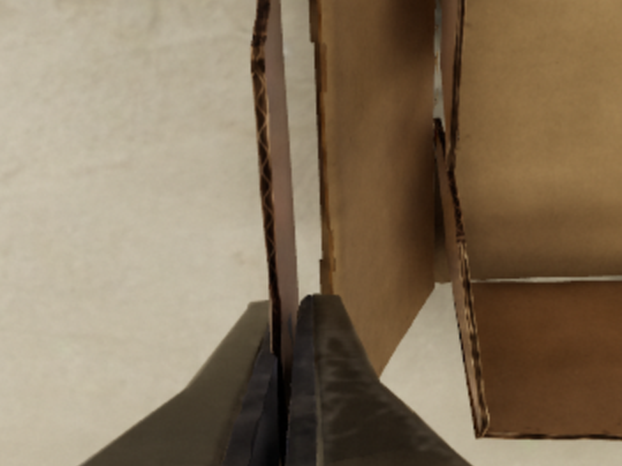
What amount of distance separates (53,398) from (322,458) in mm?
171

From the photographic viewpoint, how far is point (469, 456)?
258 mm

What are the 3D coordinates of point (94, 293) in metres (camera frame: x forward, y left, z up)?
(0.238, 0.046, -0.013)

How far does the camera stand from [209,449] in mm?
95

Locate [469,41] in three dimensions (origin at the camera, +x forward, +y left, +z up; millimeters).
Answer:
(204, -30, 36)

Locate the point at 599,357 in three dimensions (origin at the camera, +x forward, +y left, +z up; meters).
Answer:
(0.206, -0.054, -0.023)

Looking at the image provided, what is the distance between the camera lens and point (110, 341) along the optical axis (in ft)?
0.800

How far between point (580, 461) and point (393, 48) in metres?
0.124

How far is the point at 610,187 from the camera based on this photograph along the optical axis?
219 millimetres

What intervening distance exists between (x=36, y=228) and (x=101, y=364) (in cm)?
3.6

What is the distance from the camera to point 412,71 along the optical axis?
7.59 inches

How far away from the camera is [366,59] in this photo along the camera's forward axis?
17.0cm

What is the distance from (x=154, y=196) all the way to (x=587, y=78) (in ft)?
0.292

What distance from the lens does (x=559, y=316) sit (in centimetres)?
21.7

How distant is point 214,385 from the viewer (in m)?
0.113

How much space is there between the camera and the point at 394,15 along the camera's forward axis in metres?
0.179
